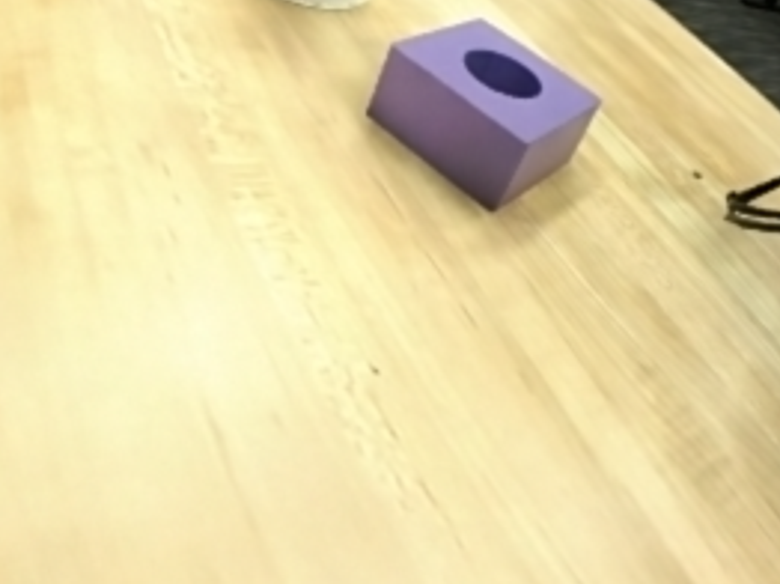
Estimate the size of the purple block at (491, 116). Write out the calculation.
True size ≈ 9.6 cm
Edge pixels: (390, 44), (560, 166)
Apparent size = sqrt((560 - 390)^2 + (166 - 44)^2) = 209 px
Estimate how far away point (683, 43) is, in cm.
61.1
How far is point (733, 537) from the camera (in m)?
0.240
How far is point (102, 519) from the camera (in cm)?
16.4
